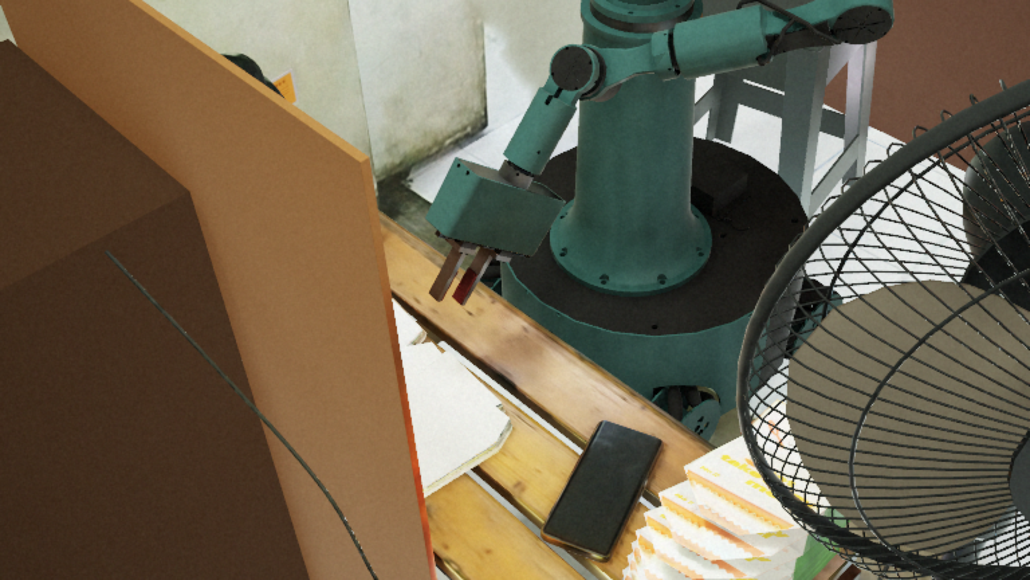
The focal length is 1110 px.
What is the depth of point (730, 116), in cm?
230.3
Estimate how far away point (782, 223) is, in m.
1.744
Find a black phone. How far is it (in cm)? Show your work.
Location: (594, 509)
Edge pixels: (570, 474), (635, 506)
Span in pixels = sqrt((635 - 570)**2 + (506 - 474)**2) = 72 px
Actual span ~ 7.9 cm
Distance = focal length * actual span / span in pixels = 1110 * 7.9 / 72 = 121.8 cm
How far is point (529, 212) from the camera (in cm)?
121.7
